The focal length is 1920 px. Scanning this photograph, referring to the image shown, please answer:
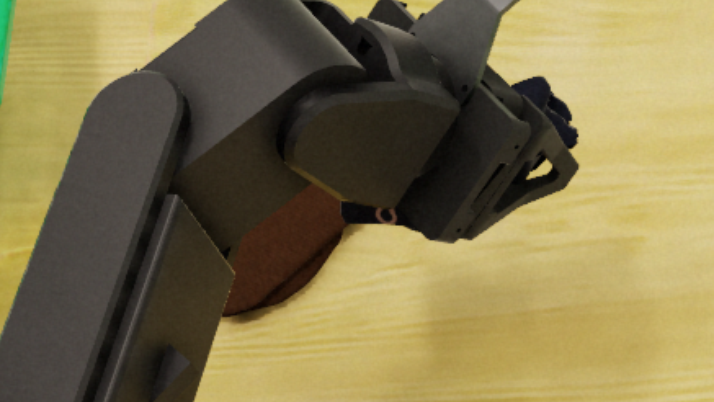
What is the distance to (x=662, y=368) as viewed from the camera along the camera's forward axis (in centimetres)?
93.2

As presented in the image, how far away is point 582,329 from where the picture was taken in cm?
95.1

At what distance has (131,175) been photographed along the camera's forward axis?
2.381 feet

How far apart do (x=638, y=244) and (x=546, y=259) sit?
0.048m

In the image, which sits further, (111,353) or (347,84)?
(347,84)

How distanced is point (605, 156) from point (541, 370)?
146 mm

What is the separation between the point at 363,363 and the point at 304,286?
5.9 centimetres

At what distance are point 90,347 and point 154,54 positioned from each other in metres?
0.436

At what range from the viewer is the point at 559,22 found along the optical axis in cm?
109.9

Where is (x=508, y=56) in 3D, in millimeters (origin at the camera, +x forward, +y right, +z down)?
(1083, 86, -82)

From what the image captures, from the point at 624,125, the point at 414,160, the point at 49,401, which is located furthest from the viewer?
the point at 624,125

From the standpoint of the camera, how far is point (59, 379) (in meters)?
0.687

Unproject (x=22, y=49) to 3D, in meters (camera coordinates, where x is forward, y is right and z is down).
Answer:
(1.113, -0.196, -0.088)

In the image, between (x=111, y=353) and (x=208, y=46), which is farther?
(x=208, y=46)

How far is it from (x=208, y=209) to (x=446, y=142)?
0.118m

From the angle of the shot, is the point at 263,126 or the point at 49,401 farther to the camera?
the point at 263,126

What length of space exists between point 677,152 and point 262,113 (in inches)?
13.88

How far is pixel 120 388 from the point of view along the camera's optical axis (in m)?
0.692

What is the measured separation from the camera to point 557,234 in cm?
99.3

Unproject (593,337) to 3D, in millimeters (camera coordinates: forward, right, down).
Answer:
(947, 116, 67)

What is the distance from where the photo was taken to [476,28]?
0.816 metres

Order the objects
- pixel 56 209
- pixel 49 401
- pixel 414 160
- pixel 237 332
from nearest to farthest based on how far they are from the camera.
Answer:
pixel 49 401
pixel 56 209
pixel 414 160
pixel 237 332

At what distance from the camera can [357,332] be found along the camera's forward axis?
0.959 m
